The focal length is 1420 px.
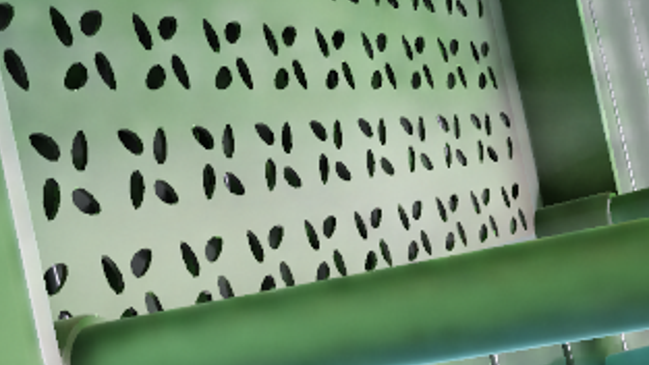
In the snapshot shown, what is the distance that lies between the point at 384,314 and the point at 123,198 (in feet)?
0.303

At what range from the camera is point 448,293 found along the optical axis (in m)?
0.170

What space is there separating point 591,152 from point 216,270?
193 mm

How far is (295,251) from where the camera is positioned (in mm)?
302

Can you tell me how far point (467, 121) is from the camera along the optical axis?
401mm

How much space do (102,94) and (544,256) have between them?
4.46 inches

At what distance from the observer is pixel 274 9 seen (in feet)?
1.038

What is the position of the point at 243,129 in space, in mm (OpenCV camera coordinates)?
(-17, -11, 294)

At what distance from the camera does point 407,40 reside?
37.6 cm

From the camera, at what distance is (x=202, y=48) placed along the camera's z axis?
28.7 cm

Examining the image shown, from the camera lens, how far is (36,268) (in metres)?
0.193

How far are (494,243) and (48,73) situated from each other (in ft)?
0.614

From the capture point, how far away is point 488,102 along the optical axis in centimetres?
41.9

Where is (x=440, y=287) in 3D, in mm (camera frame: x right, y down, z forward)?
(14, 13, 171)

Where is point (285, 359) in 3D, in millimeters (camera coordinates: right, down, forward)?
(-5, 22, 180)

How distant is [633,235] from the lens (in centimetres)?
16.1

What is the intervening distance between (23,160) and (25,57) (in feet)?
0.060
